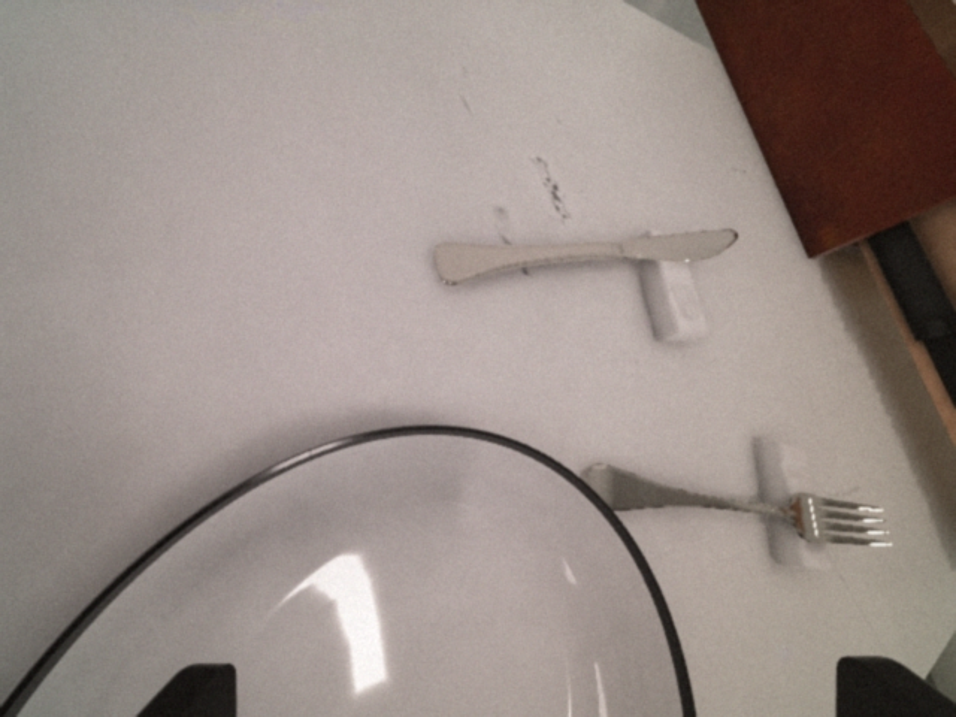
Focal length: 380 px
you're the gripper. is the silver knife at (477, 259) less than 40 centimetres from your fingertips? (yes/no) Yes.
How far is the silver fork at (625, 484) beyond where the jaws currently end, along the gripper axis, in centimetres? 12 centimetres.
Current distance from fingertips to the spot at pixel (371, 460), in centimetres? 7 centimetres.
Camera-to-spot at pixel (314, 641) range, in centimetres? 11 centimetres.
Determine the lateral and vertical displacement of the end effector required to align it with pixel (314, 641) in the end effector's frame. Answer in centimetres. Left 6 centimetres, then down 3 centimetres.
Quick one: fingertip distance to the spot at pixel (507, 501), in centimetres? 8 centimetres.
